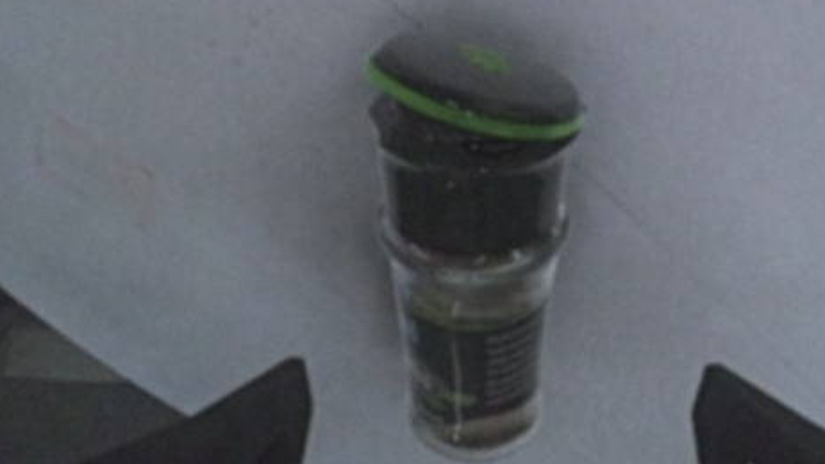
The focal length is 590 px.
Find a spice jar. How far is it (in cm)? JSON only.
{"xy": [450, 125], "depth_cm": 10.1}
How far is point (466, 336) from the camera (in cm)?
12.2
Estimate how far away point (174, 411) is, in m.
1.481
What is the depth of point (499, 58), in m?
0.110
